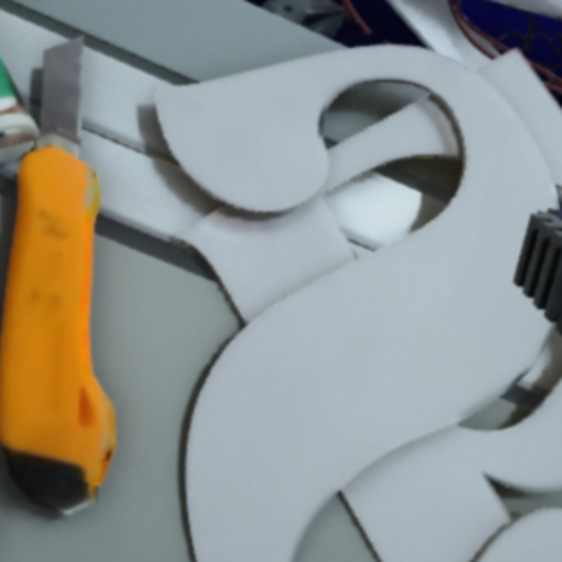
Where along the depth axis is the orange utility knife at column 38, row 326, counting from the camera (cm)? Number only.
23.4
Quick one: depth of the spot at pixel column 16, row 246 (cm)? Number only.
23.8
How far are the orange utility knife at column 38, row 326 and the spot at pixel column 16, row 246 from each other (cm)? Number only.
3.4
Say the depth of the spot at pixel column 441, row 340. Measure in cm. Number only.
27.1
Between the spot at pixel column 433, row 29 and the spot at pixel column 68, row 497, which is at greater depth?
spot at pixel column 433, row 29
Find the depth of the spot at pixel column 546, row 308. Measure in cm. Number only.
8.9
